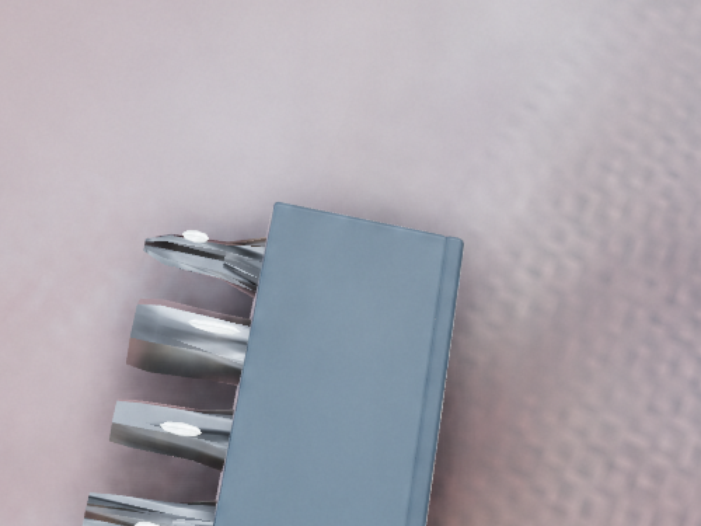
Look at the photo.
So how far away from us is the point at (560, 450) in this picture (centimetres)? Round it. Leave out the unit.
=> 14
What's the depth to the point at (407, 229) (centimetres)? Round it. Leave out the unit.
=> 13
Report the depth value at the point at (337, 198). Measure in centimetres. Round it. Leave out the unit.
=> 14
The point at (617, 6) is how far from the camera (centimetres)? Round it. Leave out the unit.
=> 16
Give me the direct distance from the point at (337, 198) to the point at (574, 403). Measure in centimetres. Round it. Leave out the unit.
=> 3
